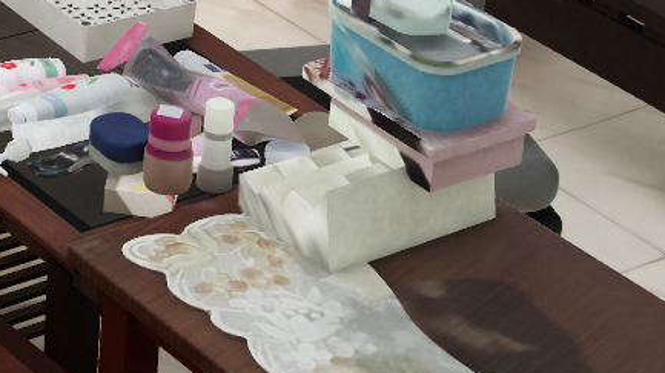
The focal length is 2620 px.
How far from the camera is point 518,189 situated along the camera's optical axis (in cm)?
388.4

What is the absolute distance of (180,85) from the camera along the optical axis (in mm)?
3309

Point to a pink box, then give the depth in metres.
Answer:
(392,141), 3.080 metres

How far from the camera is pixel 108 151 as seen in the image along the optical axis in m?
3.16

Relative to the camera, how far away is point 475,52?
306.3 cm

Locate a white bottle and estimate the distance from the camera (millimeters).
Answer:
(88, 89), 3283 millimeters

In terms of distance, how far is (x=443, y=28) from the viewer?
120.40 inches

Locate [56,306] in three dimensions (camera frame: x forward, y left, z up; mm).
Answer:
(3178, 335, -145)

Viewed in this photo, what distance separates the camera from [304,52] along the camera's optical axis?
4143mm

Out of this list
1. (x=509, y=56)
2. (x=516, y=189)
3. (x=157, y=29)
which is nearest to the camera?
(x=509, y=56)

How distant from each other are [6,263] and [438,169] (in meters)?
0.84

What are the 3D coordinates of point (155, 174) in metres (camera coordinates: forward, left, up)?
(3.130, 0.211, 0.015)

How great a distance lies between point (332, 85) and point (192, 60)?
0.38 meters

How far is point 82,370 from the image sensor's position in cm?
321.7

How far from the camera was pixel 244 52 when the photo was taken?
4.12 metres

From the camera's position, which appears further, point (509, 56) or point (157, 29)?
point (157, 29)

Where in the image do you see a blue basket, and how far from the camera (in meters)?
(418,48), 3.061 meters

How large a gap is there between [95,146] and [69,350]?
0.25 meters

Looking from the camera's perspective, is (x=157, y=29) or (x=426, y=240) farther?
(x=157, y=29)

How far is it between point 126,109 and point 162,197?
0.22 metres
